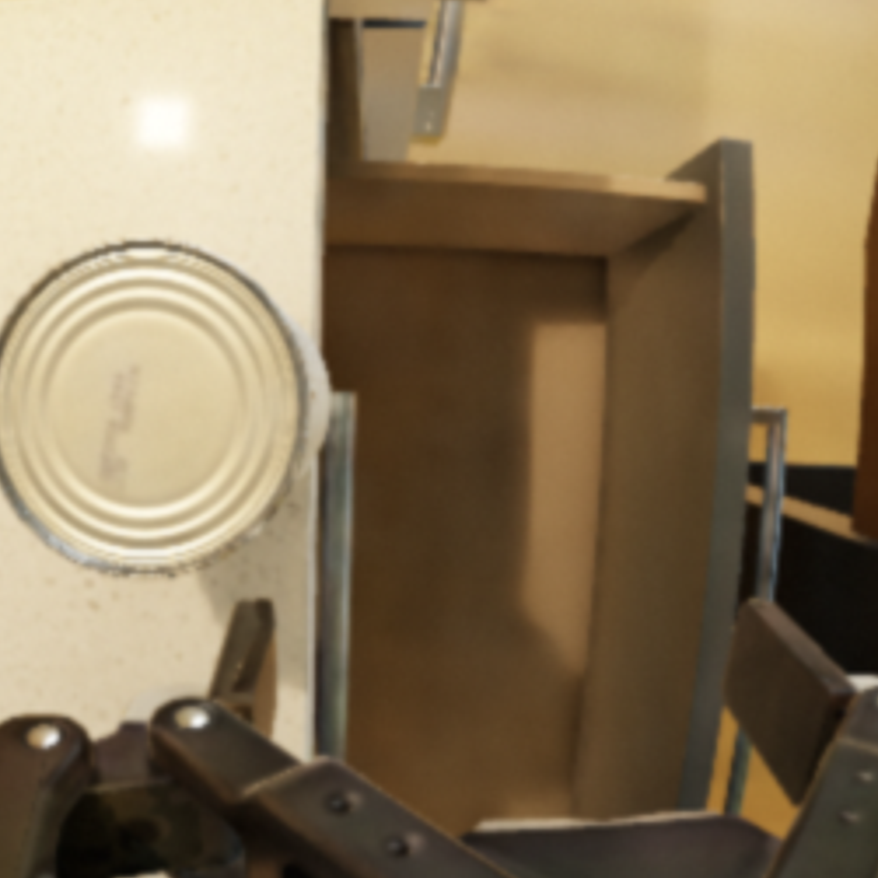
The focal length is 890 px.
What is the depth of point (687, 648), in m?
0.54
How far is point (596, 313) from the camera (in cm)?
77.1
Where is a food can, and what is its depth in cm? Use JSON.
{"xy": [131, 466], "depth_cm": 19.5}
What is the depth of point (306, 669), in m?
0.31
